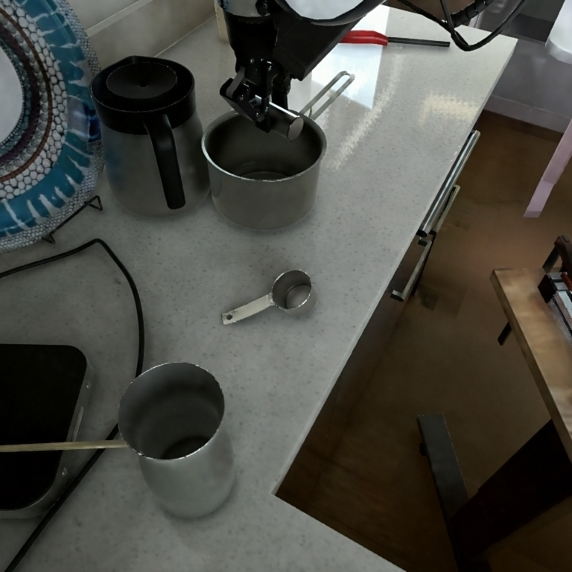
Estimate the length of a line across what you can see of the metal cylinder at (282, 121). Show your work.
Physical size: about 3.0 cm
Edge pixels: (277, 133), (288, 111)
Apparent size = sqrt((288 - 277)^2 + (133 - 111)^2) = 25 px
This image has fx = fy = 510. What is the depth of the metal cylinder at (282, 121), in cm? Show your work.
Depth = focal length * physical size / apparent size = 510 * 3.0 / 25 = 61.2 cm
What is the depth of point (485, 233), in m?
2.040
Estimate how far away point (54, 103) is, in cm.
72.5
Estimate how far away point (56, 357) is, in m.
0.553
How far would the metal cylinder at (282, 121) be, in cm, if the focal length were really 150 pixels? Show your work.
Depth = focal length * physical size / apparent size = 150 * 3.0 / 25 = 18.0 cm
